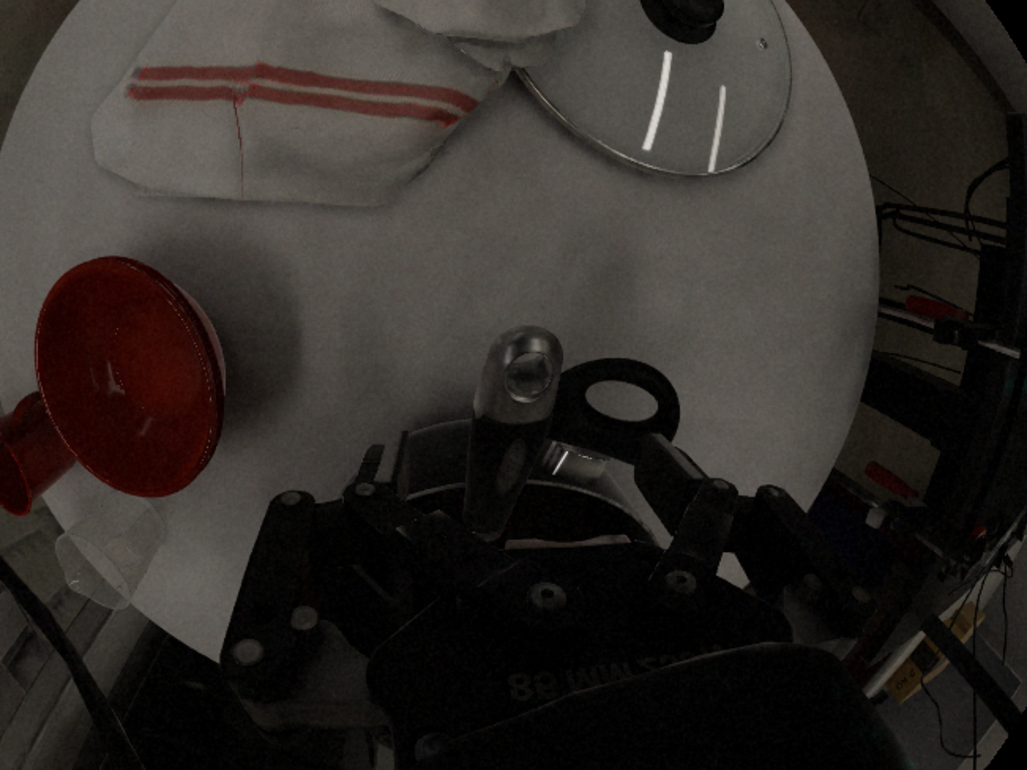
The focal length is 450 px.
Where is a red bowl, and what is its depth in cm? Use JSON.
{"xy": [125, 325], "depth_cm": 26.1}
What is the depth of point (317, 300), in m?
0.282
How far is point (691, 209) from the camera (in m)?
0.275
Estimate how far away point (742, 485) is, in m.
0.362
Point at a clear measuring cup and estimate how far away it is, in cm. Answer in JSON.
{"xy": [90, 557], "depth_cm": 28.5}
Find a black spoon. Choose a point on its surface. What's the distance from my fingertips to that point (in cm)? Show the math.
Where the fingertips would meet: at (522, 439), depth ≈ 17.0 cm
Black spoon: at (499, 456), depth ≈ 16.2 cm
Forward = object depth - fingertip depth = 16.2 - 17.0 = -0.8 cm
Right of the fingertips ≈ -1.0 cm
Down from the fingertips ≈ 0.5 cm
Total distance = sqrt(forward^2 + right^2 + down^2) = sqrt((-0.8)^2 + (-1.0)^2 + 0.5^2) = 1.4 cm
